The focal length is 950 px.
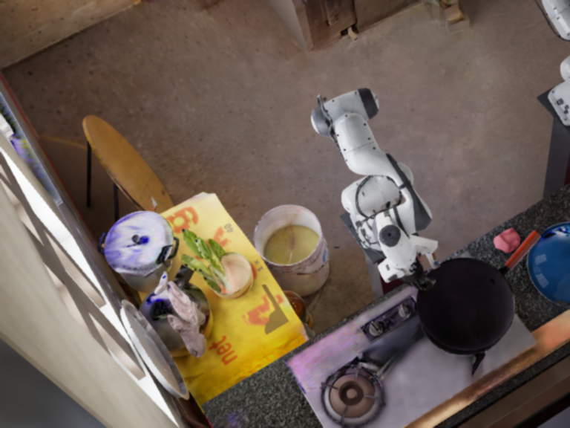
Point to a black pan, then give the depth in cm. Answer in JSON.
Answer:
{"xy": [463, 294], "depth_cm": 317.0}

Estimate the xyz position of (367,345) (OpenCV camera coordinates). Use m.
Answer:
(0.282, 0.448, 3.250)

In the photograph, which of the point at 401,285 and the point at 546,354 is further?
the point at 401,285

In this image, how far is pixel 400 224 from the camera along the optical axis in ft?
9.53

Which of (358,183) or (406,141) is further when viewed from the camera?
(406,141)

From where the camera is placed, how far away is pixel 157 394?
3.14m

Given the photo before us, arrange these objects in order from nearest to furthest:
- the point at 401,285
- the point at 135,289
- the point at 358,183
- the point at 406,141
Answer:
the point at 358,183 → the point at 401,285 → the point at 135,289 → the point at 406,141

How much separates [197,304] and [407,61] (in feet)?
6.18

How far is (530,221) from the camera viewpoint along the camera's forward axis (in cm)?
346.1

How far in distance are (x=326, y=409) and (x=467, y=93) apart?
6.799 ft

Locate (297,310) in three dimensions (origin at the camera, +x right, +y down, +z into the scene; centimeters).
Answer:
(5.4, 40.3, 400.1)

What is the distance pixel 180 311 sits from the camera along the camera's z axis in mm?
3487

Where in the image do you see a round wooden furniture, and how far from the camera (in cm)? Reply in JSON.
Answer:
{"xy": [130, 179], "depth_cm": 423.6}

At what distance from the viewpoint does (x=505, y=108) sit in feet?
15.02

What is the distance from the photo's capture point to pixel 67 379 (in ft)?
5.57

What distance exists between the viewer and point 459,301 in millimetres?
3164

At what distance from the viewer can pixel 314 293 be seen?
14.081 feet

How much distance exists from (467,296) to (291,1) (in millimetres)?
1971

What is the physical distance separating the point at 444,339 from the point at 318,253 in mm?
1052
